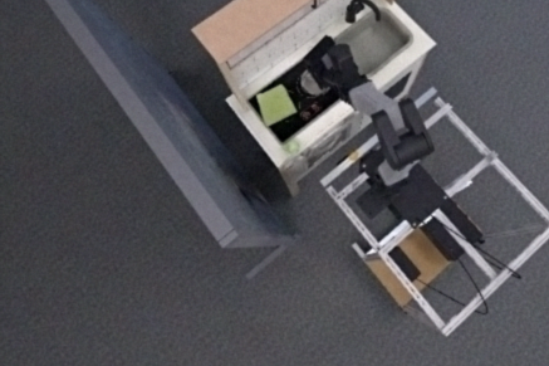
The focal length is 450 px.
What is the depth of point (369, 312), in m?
1.83
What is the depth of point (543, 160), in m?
2.02
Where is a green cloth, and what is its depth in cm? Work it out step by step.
Position in the image: (275, 106)
Edge pixels: (260, 111), (290, 96)
Span in pixels = sqrt((290 - 260)^2 + (111 - 96)^2) = 34 px
Real span ≈ 10.3 cm
Distance = focal length * real span / span in pixels = 450 * 10.3 / 34 = 136.3 cm
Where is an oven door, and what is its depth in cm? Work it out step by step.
Position in the image: (300, 166)
Edge pixels: (292, 174), (361, 118)
Span in pixels = sqrt((361 - 292)^2 + (174 - 118)^2) = 89 px
Real span ≈ 31.7 cm
Distance = focal length * real span / span in pixels = 450 * 31.7 / 89 = 160.3 cm
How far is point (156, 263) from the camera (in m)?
1.90
